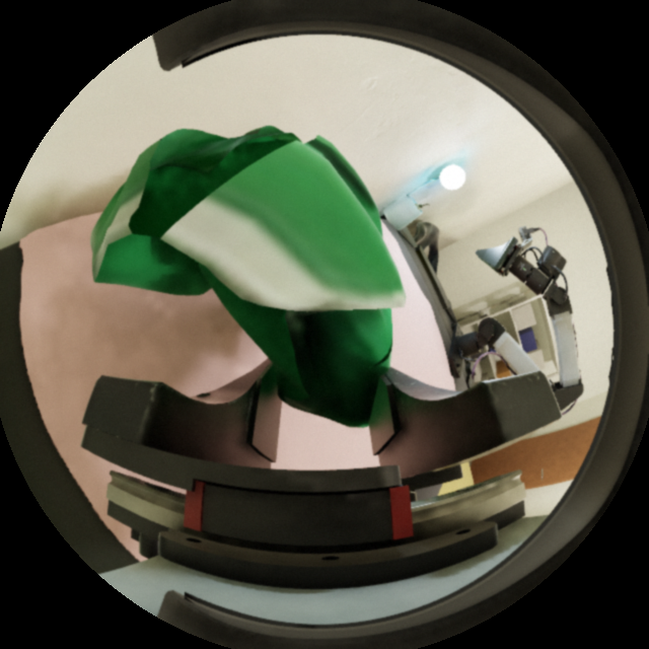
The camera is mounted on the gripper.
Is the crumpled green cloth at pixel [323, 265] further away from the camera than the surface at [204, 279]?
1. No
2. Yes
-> 1
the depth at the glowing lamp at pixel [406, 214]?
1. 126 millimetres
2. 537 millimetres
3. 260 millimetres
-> 2
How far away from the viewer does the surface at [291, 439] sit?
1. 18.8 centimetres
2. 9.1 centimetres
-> 1
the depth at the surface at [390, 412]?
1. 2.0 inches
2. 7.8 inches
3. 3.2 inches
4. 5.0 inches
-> 3
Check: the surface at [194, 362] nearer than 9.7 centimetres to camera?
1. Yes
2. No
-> 2
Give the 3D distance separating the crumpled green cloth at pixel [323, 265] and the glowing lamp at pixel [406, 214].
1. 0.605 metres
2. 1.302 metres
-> 1
